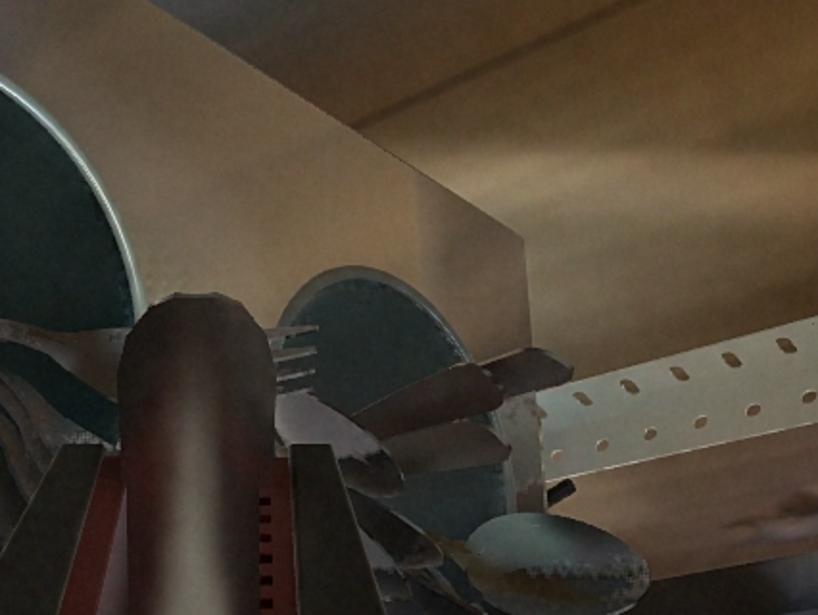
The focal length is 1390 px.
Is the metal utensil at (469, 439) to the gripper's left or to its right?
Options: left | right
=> right
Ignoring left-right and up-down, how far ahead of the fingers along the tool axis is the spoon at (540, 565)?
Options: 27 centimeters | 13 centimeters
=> 27 centimeters
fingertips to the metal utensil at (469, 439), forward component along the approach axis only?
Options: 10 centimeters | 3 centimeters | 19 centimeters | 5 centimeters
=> 19 centimeters
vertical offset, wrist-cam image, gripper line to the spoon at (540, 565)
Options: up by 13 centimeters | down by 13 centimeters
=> down by 13 centimeters
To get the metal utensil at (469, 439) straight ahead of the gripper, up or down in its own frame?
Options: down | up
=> down
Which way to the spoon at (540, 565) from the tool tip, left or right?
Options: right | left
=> right
